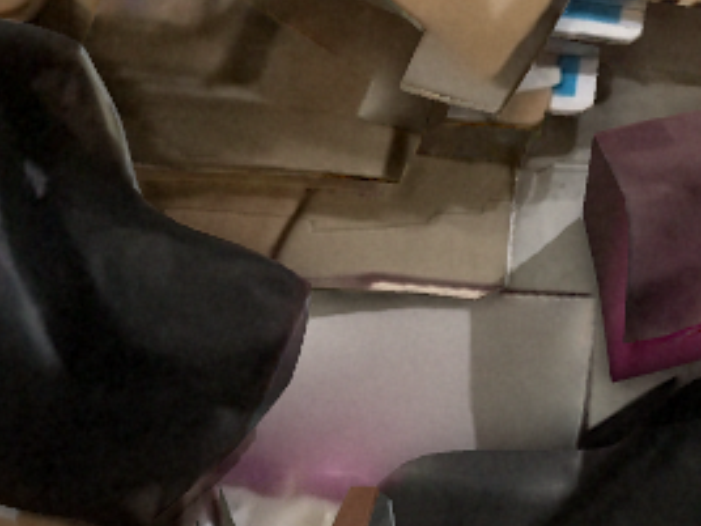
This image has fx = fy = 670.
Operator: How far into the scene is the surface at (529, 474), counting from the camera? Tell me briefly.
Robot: I'd estimate 31.7 centimetres.
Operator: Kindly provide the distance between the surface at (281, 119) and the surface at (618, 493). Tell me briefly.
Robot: About 28.1 centimetres apart.
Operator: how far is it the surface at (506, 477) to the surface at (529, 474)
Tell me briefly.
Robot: It's about 1.2 centimetres.
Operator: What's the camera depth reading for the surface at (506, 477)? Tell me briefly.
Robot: Roughly 31.9 centimetres from the viewpoint.
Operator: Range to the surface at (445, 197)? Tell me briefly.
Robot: 42.1 centimetres, roughly.
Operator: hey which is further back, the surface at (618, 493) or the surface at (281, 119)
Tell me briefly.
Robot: The surface at (281, 119) sits farther back.
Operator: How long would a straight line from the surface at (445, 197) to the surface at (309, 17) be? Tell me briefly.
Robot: Straight line: 12.9 centimetres.
